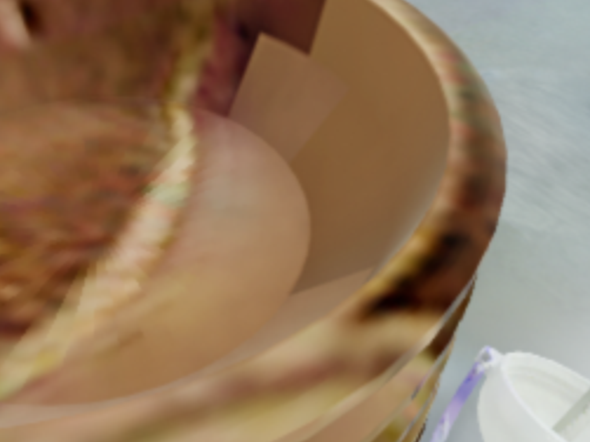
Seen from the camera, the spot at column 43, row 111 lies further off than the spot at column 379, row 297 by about 6.0 centimeters.
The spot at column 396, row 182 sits 8.7 centimeters from the camera.
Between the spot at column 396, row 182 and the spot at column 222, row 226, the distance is 3.0 centimeters.
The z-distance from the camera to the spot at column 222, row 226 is 9.9 centimeters.
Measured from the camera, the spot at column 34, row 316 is 8.4 centimeters away.
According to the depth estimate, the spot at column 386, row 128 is 9.4 centimeters from the camera.
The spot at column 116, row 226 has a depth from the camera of 9.9 centimeters.
